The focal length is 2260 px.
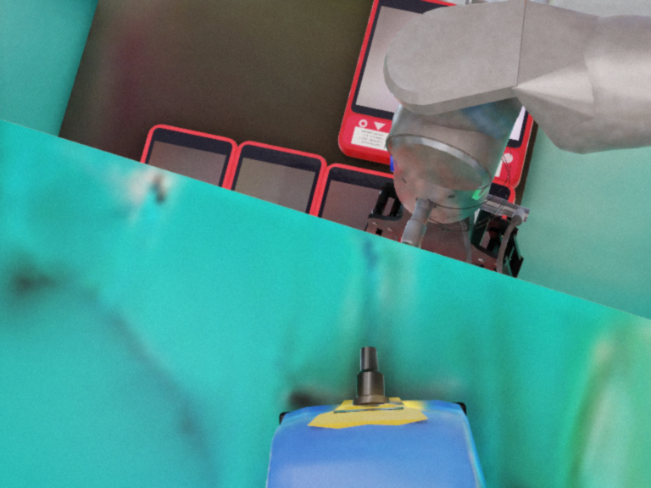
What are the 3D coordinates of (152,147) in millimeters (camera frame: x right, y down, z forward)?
(-117, -65, 1524)

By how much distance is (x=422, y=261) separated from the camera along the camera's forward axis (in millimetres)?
997

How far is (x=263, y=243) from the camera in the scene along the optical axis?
39.50 inches

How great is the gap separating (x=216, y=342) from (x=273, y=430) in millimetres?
47

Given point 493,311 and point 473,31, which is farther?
point 473,31

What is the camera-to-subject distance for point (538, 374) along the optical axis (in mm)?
977

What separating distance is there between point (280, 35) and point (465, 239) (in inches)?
11.29

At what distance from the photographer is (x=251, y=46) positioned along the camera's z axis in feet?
5.146

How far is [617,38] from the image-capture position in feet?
3.722

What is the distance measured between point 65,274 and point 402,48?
0.252 metres

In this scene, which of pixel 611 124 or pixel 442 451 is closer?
pixel 442 451

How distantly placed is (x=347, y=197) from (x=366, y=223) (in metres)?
0.022

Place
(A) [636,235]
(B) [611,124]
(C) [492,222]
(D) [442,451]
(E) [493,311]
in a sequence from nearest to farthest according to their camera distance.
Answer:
(D) [442,451], (E) [493,311], (B) [611,124], (C) [492,222], (A) [636,235]

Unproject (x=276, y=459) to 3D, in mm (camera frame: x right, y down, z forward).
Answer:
(-19, 83, 869)

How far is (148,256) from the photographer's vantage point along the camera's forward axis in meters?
1.004

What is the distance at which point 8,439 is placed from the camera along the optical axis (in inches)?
38.59

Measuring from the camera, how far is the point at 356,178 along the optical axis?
151.0 cm

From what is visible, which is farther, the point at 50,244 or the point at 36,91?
the point at 36,91

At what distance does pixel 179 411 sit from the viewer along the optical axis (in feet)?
3.215

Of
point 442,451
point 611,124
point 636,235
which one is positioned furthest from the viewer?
point 636,235

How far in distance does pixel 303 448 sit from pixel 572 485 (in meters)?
0.148

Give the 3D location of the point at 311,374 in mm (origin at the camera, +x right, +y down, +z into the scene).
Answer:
(-6, 57, 982)

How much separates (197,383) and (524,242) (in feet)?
1.874
